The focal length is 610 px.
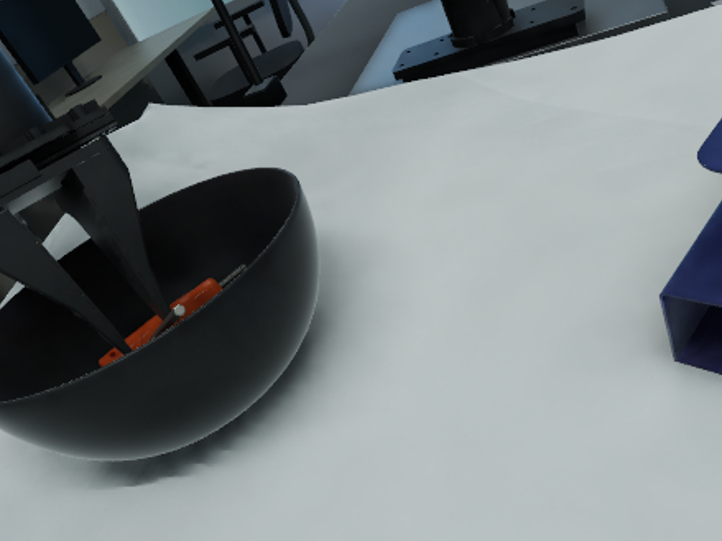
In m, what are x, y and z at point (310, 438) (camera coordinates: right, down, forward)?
(-0.020, 0.066, 0.249)

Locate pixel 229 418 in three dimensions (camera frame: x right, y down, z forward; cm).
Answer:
(-5.4, 6.0, 25.6)

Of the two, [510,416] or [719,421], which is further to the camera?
[510,416]

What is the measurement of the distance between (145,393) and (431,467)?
0.103 m

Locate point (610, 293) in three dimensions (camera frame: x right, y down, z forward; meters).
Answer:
(0.099, 0.009, 0.242)

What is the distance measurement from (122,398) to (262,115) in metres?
0.332

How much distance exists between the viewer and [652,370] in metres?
0.208

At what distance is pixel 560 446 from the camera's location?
0.659 feet

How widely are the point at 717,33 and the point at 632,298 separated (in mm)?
238

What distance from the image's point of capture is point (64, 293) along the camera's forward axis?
253mm

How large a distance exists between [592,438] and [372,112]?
322mm

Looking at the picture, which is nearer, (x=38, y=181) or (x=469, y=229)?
(x=38, y=181)

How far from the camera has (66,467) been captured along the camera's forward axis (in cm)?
29.3

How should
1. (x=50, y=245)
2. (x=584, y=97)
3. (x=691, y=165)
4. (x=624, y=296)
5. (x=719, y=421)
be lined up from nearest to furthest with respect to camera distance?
(x=719, y=421) < (x=624, y=296) < (x=691, y=165) < (x=584, y=97) < (x=50, y=245)

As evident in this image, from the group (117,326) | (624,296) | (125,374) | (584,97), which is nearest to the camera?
(125,374)

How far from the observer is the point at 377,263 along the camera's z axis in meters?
0.327

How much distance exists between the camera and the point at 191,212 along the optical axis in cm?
35.7

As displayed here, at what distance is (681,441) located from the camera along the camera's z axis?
7.30 inches

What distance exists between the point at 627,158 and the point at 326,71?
2.128 ft

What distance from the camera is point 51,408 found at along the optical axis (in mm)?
214

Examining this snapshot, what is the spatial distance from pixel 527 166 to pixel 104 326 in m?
0.233

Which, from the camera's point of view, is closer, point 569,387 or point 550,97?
point 569,387

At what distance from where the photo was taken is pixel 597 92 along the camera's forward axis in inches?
14.76
